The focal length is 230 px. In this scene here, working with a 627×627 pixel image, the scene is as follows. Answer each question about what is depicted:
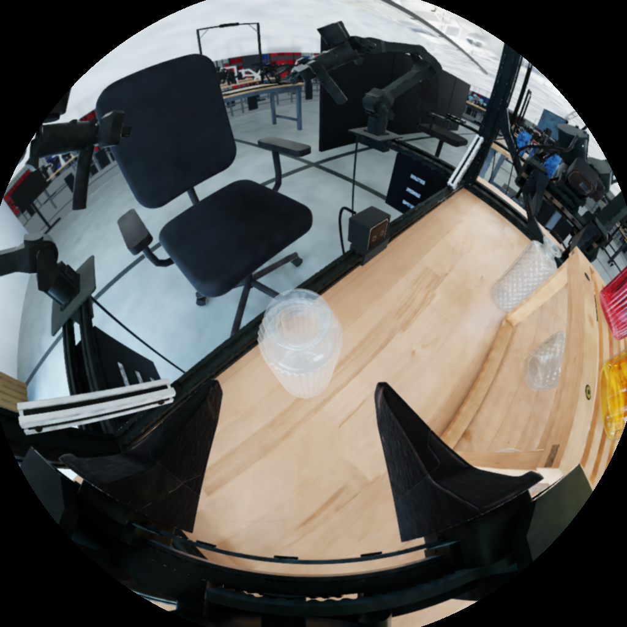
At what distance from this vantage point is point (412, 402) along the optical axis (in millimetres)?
221

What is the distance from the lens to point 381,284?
0.294m

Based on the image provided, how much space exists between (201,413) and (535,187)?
47.0cm

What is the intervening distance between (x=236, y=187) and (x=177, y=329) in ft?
2.558

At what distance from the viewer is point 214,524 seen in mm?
152

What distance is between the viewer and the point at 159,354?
0.670 meters

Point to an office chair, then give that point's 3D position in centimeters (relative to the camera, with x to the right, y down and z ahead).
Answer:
(179, 100), at (-46.3, -73.6, 43.8)

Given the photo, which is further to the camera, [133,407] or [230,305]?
[230,305]

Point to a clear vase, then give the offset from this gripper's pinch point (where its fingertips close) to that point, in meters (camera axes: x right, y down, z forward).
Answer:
[299,355], offset (0.000, -0.013, 0.026)

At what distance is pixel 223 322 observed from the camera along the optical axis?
1.097 meters

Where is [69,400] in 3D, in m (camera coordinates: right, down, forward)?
(-0.199, 0.071, 0.099)

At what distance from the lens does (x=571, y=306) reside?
0.107 m

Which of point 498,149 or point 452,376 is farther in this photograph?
point 498,149

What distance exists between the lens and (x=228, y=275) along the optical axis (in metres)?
0.603

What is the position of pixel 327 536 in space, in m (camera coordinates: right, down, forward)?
(0.014, 0.224, 0.152)

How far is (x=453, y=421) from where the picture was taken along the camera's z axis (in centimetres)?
20.2

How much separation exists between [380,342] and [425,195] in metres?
0.560

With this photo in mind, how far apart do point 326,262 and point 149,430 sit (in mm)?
1195

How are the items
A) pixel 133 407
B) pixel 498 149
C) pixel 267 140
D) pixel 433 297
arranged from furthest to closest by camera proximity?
pixel 498 149 > pixel 267 140 > pixel 433 297 > pixel 133 407
